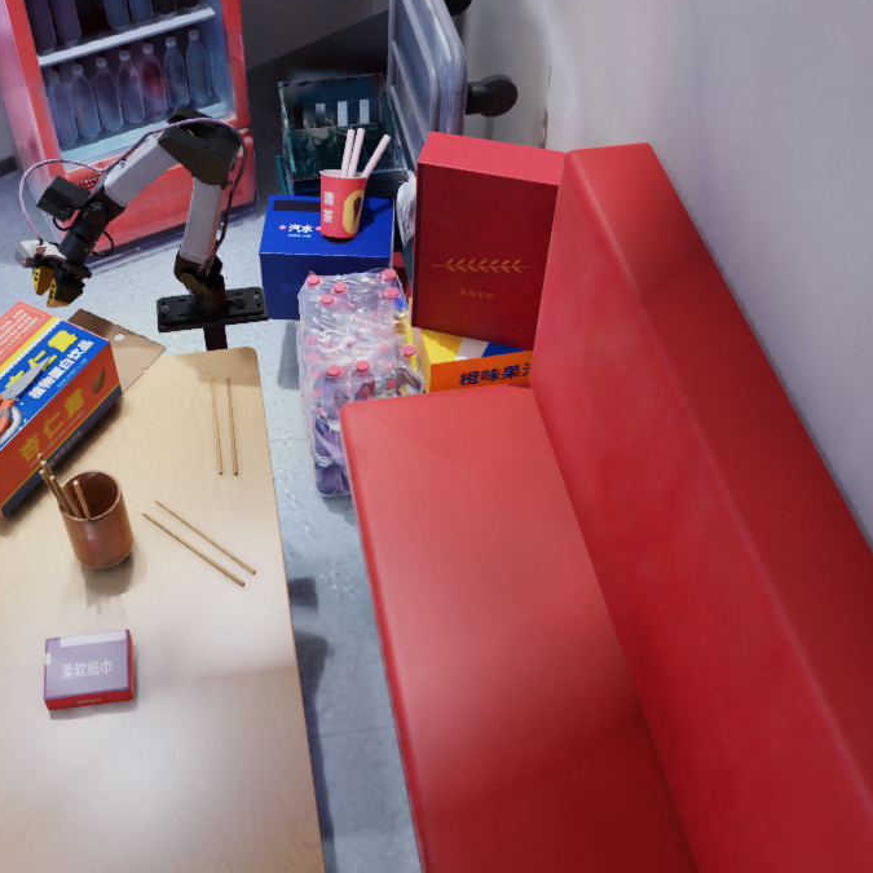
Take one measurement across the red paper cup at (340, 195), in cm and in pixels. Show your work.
Actual size ≈ 26.8 cm
Opposite edges: (326, 235), (364, 130)
Size in pixels = sqrt((364 - 326)^2 + (235 - 130)^2) = 112 px
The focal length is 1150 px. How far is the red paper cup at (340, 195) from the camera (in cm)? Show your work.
Depth = focal length * actual size / size in pixels = 1150 * 26.8 / 112 = 275.2 cm
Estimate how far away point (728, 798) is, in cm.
159.8
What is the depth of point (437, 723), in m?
1.96
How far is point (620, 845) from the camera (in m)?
1.81
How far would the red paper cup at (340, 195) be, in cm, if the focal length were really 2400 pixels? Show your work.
Depth = focal length * actual size / size in pixels = 2400 * 26.8 / 112 = 574.3 cm
